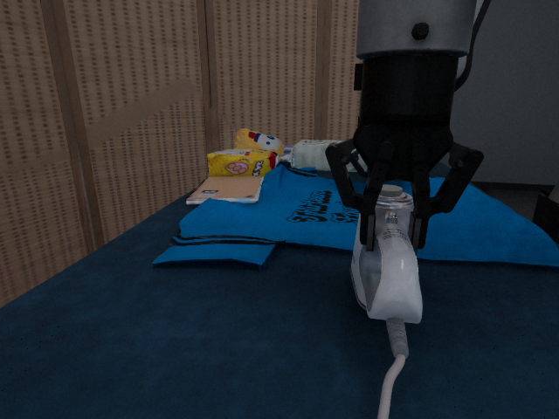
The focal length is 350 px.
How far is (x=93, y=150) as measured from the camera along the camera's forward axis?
4.143 feet

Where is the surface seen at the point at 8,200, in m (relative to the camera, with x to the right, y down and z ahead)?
(-0.803, -0.027, 1.072)

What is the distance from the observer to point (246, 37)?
4.662ft

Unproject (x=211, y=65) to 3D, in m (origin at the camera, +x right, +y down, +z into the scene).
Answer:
(-0.270, -0.581, 1.416)

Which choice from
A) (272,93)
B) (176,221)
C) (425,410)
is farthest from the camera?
(272,93)

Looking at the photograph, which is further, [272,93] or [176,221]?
[272,93]

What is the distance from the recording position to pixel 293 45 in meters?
1.478

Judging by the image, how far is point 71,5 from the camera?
1124 millimetres

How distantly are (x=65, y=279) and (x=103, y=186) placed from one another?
0.958 metres

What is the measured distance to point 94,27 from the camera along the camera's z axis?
1.173m

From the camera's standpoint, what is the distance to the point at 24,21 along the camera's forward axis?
1043mm

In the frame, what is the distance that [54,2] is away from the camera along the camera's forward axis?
43.23 inches

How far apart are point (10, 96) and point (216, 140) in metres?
0.691

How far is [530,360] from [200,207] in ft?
1.737

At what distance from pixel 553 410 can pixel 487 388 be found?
1.71 inches

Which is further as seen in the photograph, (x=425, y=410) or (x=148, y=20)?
(x=148, y=20)

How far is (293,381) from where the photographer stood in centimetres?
28.6
